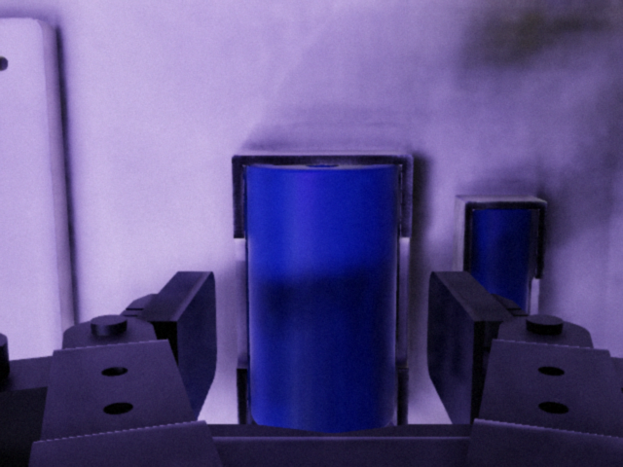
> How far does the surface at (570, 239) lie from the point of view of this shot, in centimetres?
17.4 centimetres.
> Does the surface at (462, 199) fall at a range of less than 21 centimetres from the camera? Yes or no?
Yes.
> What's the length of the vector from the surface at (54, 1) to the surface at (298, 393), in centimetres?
roughly 10.7 centimetres
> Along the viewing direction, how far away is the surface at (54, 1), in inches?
About 6.5 inches from the camera.
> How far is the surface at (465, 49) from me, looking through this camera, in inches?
That's 6.6 inches.
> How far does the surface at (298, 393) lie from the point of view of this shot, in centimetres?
Approximately 14.7 centimetres.
